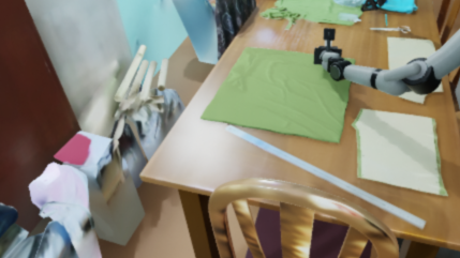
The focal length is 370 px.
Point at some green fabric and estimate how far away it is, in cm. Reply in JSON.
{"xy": [314, 2], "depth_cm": 197.9}
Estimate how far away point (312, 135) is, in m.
1.165
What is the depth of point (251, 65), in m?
1.508
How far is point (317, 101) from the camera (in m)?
1.302
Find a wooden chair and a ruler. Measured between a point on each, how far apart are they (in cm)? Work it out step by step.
Wooden chair: at (307, 254), depth ≈ 83.4 cm
Ruler: at (375, 202), depth ≈ 96.1 cm
Offset across the image ≈ 21.1 cm
Depth offset = 96.1 − 83.4 = 12.7 cm
Total distance = √(offset across the image² + depth offset²) = √(21.1² + 12.7²) = 24.6 cm
